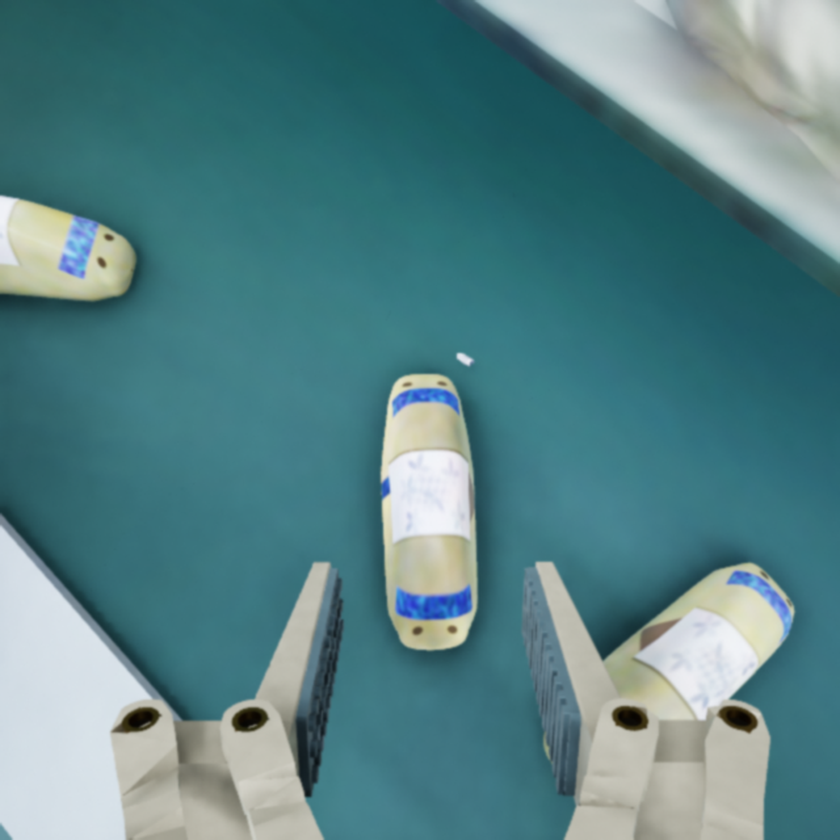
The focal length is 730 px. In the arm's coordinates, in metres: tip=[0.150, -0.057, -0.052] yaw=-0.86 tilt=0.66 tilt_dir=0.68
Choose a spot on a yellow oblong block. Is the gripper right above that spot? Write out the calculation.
Yellow oblong block: at (439, 491)
Where the gripper would land: (428, 607)
Offset right in the picture: about 0.003 m
Offset up in the picture: about 0.032 m
Picture right, in the arm's axes = (cos(yaw), sin(yaw)) = (cos(-0.86), sin(-0.86)) = (0.652, -0.758)
Picture up, in the arm's axes = (-sin(yaw), cos(yaw)) = (0.758, 0.652)
Move = offset right * picture right + offset up * picture up = 0.003 * (0.652, -0.758) + 0.032 * (0.758, 0.652) = (0.026, 0.019) m
New position = tip + move = (0.150, -0.057) + (0.026, 0.019) = (0.176, -0.038) m
Distance to move = sqrt(0.026^2 + 0.019^2) = 0.032 m
Lined up (within 0.02 m)? 0.032 >= 0.02, so no
